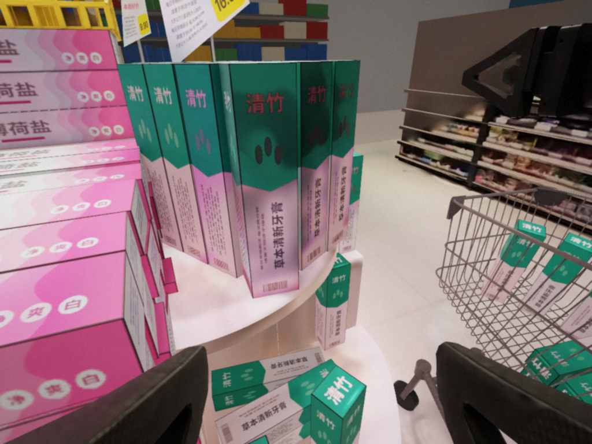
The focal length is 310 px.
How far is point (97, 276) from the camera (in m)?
0.152
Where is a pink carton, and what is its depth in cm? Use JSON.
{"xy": [63, 45], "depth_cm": 33.8}
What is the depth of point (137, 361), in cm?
13.9
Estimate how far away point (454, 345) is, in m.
0.082
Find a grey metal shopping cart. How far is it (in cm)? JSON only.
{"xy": [543, 195], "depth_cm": 78.1}
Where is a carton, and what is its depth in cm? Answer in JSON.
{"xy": [270, 173], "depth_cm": 26.7}
